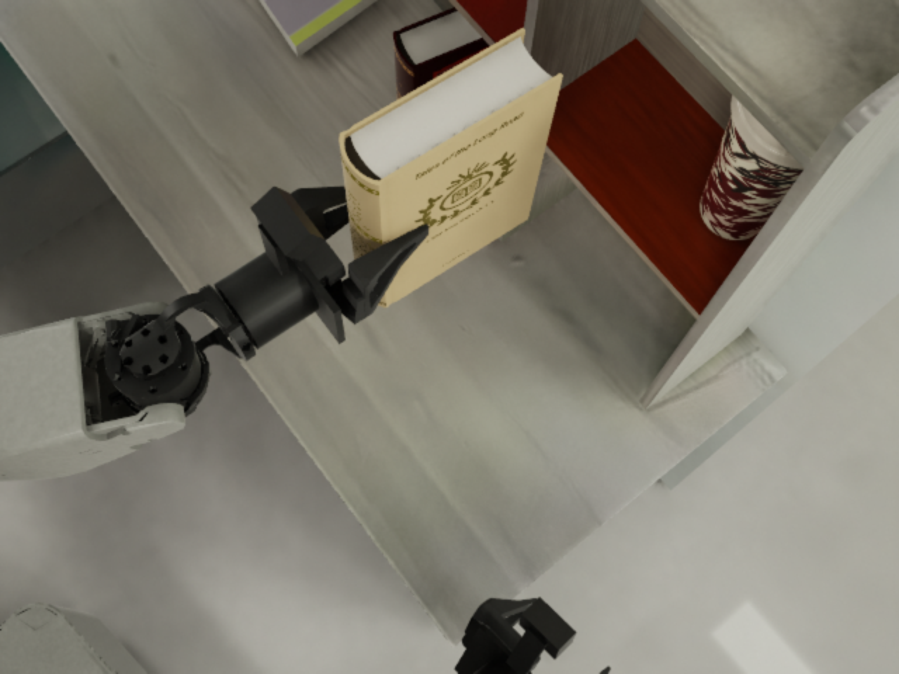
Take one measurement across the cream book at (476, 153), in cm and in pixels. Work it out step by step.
True size: about 17.1 cm
Opposite edges: (349, 227), (554, 109)
Size in the image = sqrt((554 - 349)^2 + (227 - 109)^2) = 237 px
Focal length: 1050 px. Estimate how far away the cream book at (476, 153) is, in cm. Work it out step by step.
Distance from the camera = focal length * true size / size in the image = 1050 * 17.1 / 237 = 75.8 cm
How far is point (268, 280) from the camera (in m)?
0.746
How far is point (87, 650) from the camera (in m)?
1.497
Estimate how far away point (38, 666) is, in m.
1.488
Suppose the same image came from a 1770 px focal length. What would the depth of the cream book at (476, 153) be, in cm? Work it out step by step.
Distance from the camera = focal length * true size / size in the image = 1770 * 17.1 / 237 = 127.7 cm
